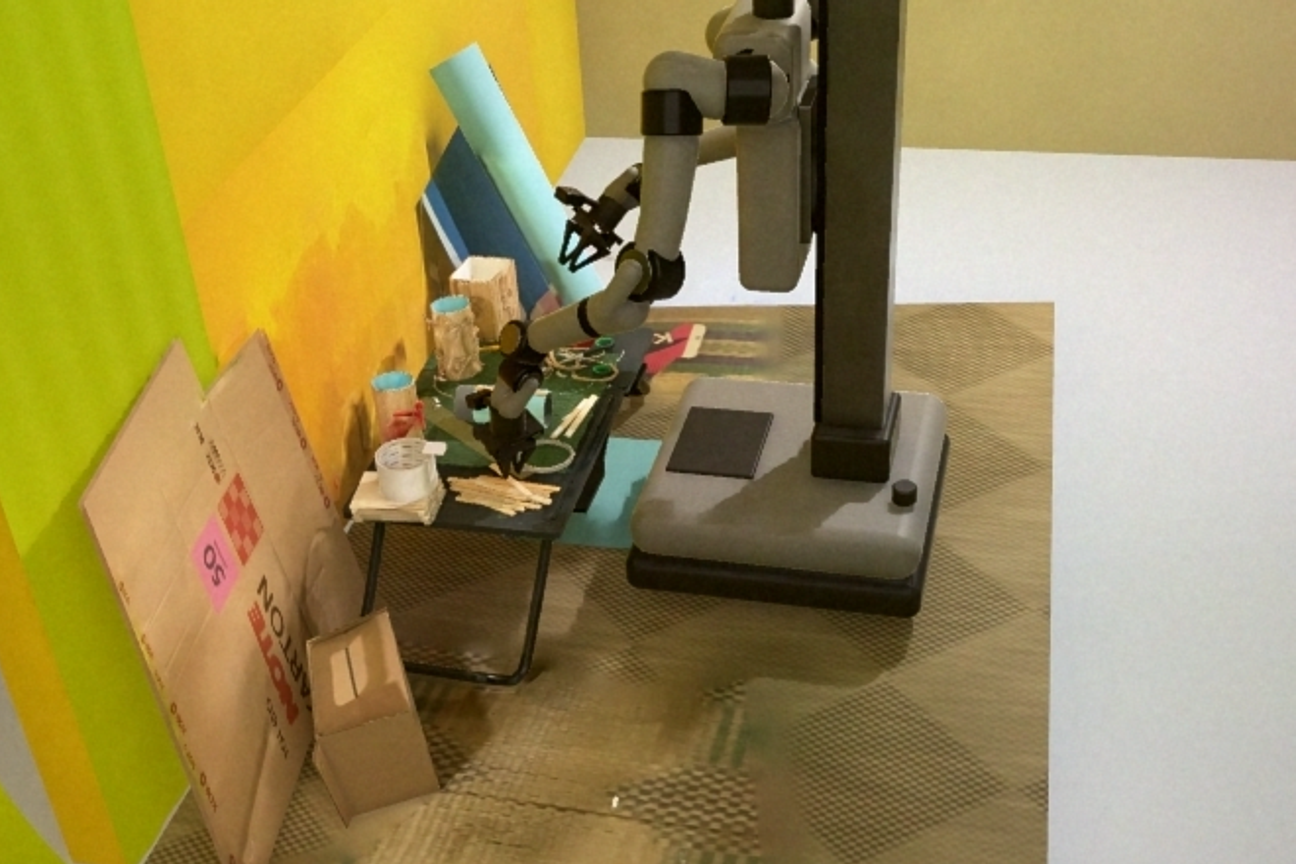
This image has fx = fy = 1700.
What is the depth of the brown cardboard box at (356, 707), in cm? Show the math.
Actual size ≈ 29.1 cm
Opposite edges: (333, 630), (386, 806)
Apparent size = sqrt((386 - 333)^2 + (806 - 630)^2) = 184 px
Depth = focal length * actual size / apparent size = 1700 * 29.1 / 184 = 268.9 cm
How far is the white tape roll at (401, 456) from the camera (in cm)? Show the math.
Actual size ≈ 9.5 cm
Opposite edges: (377, 469), (435, 469)
Apparent size = 435 - 377 = 58 px
Depth = focal length * actual size / apparent size = 1700 * 9.5 / 58 = 278.4 cm
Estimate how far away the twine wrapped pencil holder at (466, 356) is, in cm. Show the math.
Actual size ≈ 15.0 cm
Opposite edges: (446, 296), (459, 378)
Apparent size = sqrt((459 - 446)^2 + (378 - 296)^2) = 83 px
Depth = focal length * actual size / apparent size = 1700 * 15.0 / 83 = 307.2 cm
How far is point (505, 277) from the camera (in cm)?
317.1
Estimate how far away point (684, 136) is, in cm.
233.6
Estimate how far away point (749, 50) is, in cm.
237.5
